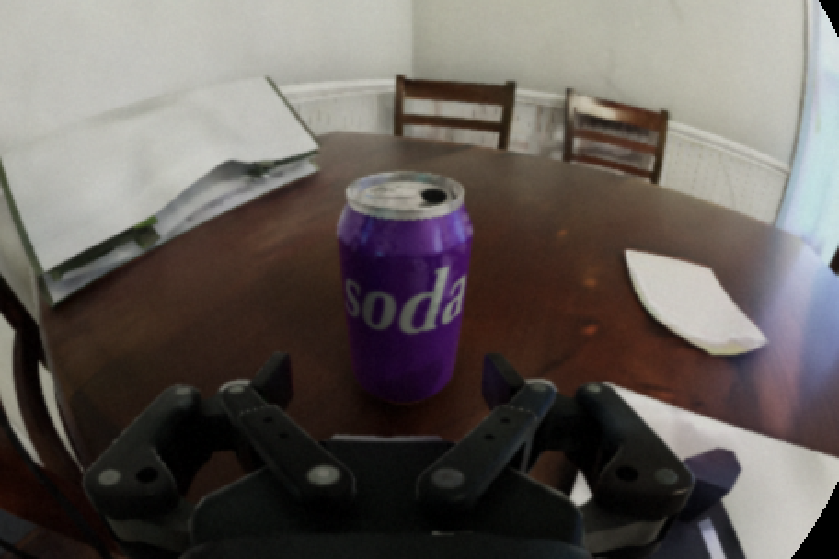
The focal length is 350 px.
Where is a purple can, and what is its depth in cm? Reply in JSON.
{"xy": [385, 249], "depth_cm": 13.8}
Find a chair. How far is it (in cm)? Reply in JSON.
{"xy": [611, 109], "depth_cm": 102.5}
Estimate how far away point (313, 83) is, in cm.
98.0
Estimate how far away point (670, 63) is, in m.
0.861
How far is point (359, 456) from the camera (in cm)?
7.5
